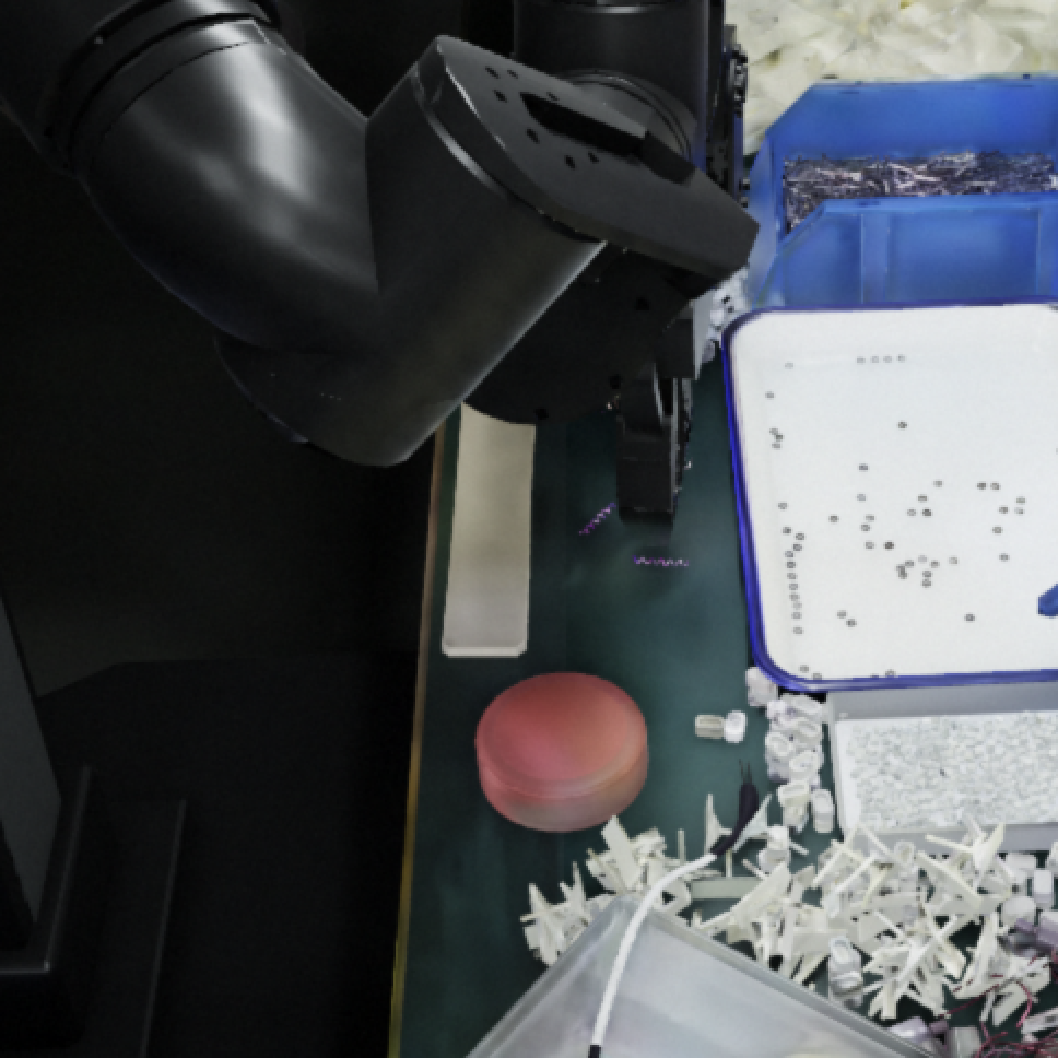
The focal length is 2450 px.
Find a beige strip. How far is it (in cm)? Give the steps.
Pixel: (495, 523)
Edge pixels: (452, 528), (530, 533)
Size in pixels = sqrt((530 - 452)^2 + (533 - 528)^2) = 78 px
Real size ≈ 4.1 cm
Distance from the camera = focal length * real size / size in pixels = 2450 * 4.1 / 78 = 128.8 cm
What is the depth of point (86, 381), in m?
2.594
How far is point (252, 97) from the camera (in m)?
0.698
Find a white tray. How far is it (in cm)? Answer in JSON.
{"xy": [1035, 383], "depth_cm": 135.4}
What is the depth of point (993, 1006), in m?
1.048
